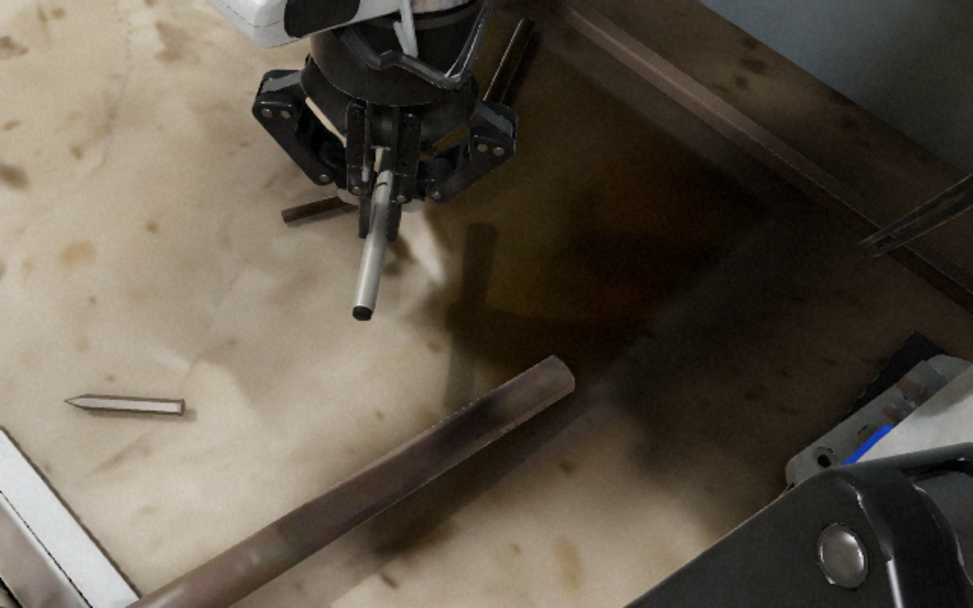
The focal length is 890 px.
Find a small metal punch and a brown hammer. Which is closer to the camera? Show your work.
Small metal punch: pixel (152, 406), depth ~ 49.4 cm
Brown hammer: pixel (195, 585), depth ~ 41.4 cm
Comparison: 41.4 < 49.4
Closer to the camera: brown hammer
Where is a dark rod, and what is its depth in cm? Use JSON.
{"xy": [510, 55], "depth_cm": 68.9}
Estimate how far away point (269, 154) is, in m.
0.624
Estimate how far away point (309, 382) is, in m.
0.524
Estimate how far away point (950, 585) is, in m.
0.085
